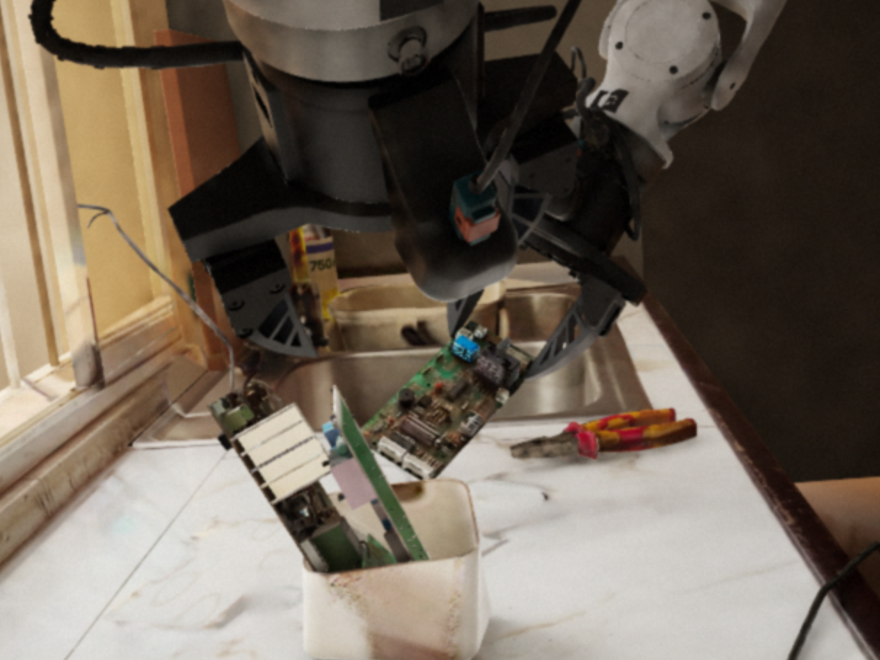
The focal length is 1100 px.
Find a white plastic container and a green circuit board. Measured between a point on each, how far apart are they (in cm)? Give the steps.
White plastic container: pixel (441, 624), depth ~ 61.2 cm
Green circuit board: pixel (345, 461), depth ~ 59.1 cm
Difference across the image ~ 10.7 cm
Depth difference = 61.2 - 59.1 = 2.1 cm
Distance = sqrt(difference across the image**2 + depth difference**2) = sqrt(10.7**2 + 2.1**2) = 10.9 cm
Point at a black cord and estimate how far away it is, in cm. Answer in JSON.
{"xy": [841, 576], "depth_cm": 67.0}
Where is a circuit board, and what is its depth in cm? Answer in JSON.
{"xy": [268, 445], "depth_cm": 61.3}
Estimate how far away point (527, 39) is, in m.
1.978
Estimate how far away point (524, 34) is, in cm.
197.7
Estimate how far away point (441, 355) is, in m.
0.820
